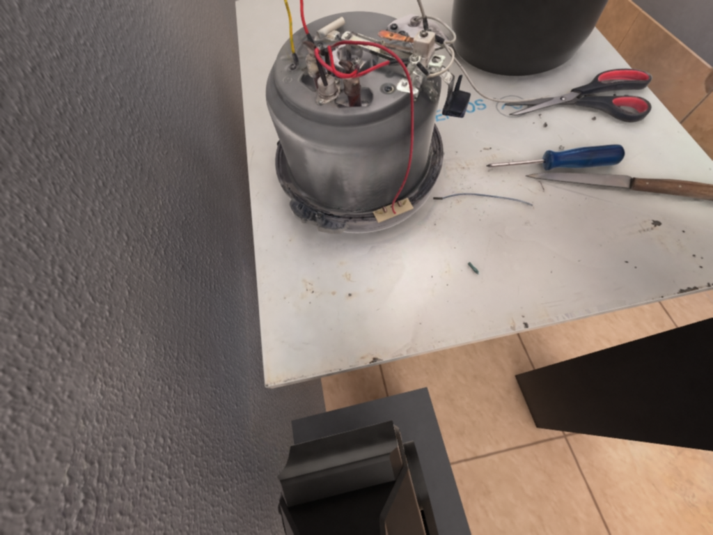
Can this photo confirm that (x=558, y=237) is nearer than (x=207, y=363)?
Yes

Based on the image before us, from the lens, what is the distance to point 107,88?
0.334 meters

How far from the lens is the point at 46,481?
0.188 m

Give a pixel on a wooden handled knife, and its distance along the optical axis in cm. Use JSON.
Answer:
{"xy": [693, 190], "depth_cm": 35.2}

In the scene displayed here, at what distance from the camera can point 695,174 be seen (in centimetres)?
37.1

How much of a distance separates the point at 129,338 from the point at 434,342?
11.24 inches

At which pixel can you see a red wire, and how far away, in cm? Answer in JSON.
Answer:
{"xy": [411, 90], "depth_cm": 22.8}

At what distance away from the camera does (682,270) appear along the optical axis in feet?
1.079

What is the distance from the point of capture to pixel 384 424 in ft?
0.623

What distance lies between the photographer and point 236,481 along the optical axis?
0.386m

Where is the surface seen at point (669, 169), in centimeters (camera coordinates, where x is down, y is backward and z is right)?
(-11.7, -37.8, 37.3)

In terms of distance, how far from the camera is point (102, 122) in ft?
1.025

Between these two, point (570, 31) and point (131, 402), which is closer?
point (131, 402)

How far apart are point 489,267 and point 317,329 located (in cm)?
20.4

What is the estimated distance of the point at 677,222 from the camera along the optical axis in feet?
1.149

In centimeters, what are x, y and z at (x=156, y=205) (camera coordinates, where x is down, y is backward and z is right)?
(-7.1, -36.7, -23.2)

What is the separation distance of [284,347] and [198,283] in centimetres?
15.9

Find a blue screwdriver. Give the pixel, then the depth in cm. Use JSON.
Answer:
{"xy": [573, 155], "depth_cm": 37.7}

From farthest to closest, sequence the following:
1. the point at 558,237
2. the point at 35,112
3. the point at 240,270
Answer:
1. the point at 240,270
2. the point at 558,237
3. the point at 35,112

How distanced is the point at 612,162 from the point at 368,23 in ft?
1.054
